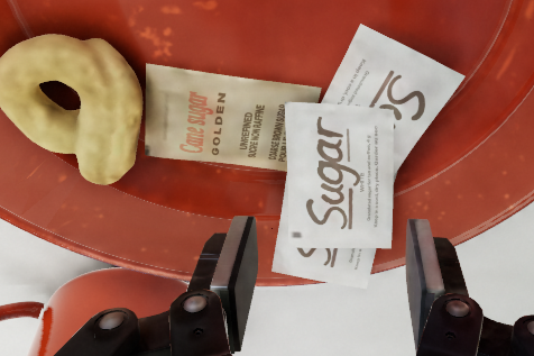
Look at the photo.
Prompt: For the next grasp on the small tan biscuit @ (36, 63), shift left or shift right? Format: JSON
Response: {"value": "left"}

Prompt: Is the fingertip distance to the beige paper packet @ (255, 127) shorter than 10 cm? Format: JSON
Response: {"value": true}

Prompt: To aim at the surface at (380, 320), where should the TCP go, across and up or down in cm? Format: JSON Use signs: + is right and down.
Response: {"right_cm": 2.5, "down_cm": 10.9}

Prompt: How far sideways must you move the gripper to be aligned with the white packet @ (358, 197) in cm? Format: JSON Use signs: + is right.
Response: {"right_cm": 1.0}

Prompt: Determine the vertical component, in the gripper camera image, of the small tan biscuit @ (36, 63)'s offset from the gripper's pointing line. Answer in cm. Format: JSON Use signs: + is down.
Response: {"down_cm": -5.5}

